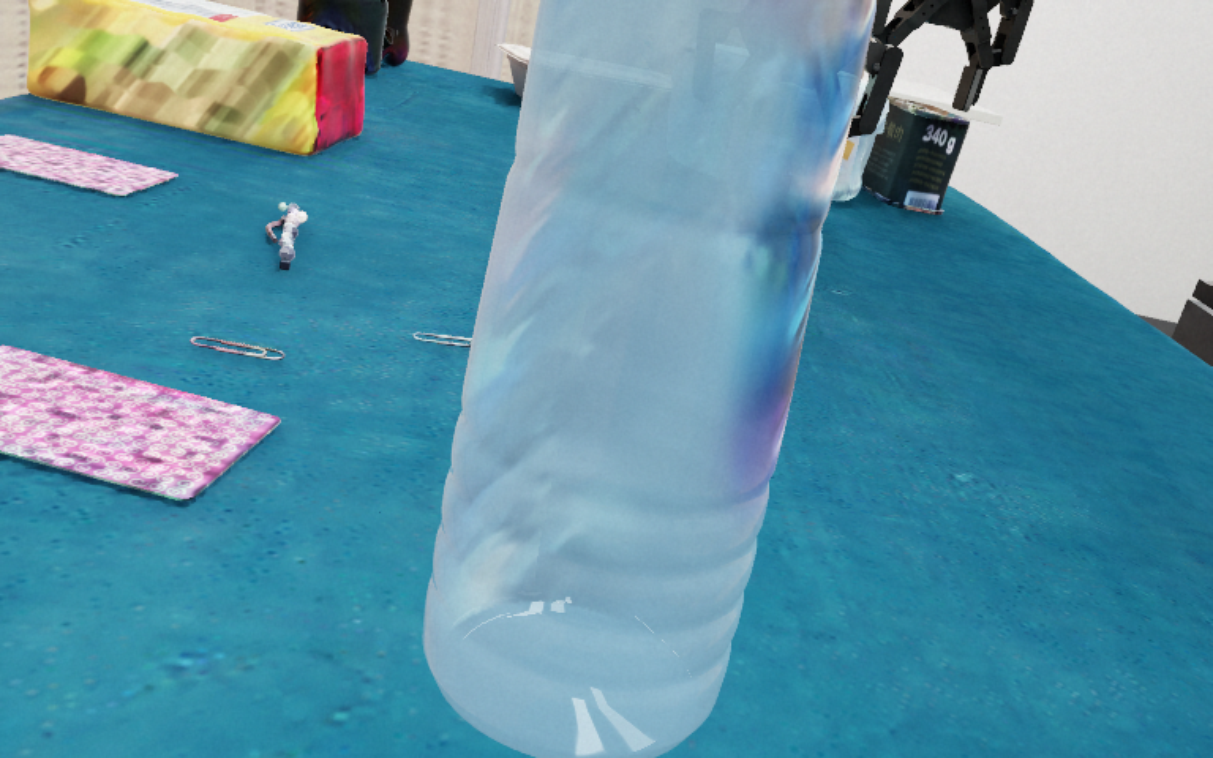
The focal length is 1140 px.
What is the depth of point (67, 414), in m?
0.305
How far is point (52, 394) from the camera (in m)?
0.314
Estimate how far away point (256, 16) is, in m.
0.695
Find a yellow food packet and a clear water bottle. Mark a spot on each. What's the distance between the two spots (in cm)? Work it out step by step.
Yellow food packet: pixel (210, 51), depth ≈ 64.4 cm
Clear water bottle: pixel (659, 183), depth ≈ 17.8 cm
Offset in the image plane ≈ 28.0 cm
Depth offset = 64.4 - 17.8 = 46.6 cm
Distance = √(offset in the image plane² + depth offset²) = √(28.0² + 46.6²) = 54.4 cm
